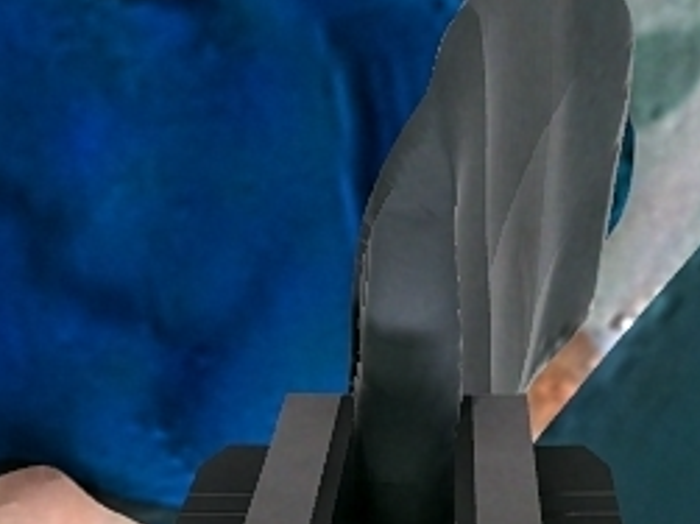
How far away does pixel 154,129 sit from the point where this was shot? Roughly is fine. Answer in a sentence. Measured from the camera, pixel 154,129 is 31 cm away.
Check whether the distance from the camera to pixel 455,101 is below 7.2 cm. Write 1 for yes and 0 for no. 0
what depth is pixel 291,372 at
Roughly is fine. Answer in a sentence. Pixel 291,372 appears at a camera distance of 33 cm.
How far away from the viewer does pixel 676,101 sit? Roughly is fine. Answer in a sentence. In camera coordinates, pixel 676,101 has a depth of 33 cm.
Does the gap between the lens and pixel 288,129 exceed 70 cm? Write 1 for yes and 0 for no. 0
